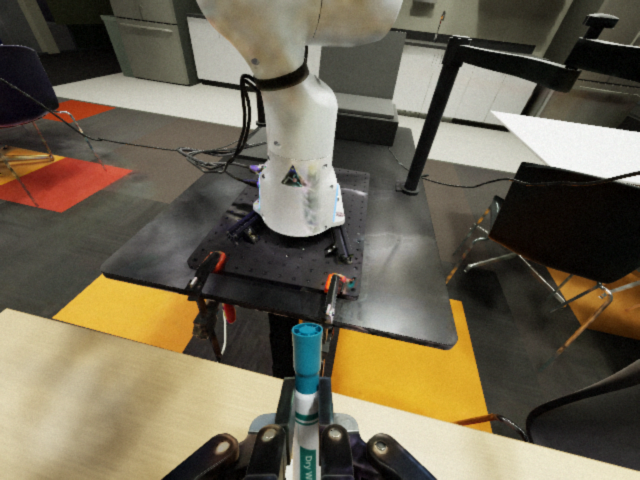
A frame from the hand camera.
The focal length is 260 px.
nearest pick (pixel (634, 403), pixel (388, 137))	pixel (634, 403)
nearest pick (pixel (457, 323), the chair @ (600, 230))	chair @ (600, 230)
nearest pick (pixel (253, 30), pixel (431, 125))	pixel (253, 30)
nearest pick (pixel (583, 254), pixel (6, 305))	pixel (583, 254)
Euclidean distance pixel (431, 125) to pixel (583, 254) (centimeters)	77.5
